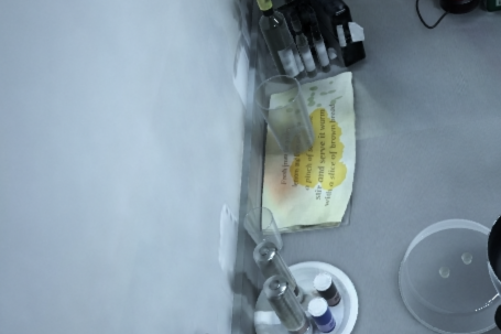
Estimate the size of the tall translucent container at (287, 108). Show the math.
Actual size ≈ 21.1 cm
Edge pixels: (269, 77), (306, 150)
Apparent size = √((306 - 269)² + (150 - 77)²) = 82 px
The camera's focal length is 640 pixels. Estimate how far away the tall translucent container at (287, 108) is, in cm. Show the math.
Depth = focal length · actual size / apparent size = 640 · 21.1 / 82 = 164.7 cm
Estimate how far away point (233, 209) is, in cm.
144.1
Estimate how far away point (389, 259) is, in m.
1.43
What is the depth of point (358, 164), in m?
1.61
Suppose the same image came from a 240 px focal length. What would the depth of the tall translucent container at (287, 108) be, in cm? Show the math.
Depth = focal length · actual size / apparent size = 240 · 21.1 / 82 = 61.8 cm
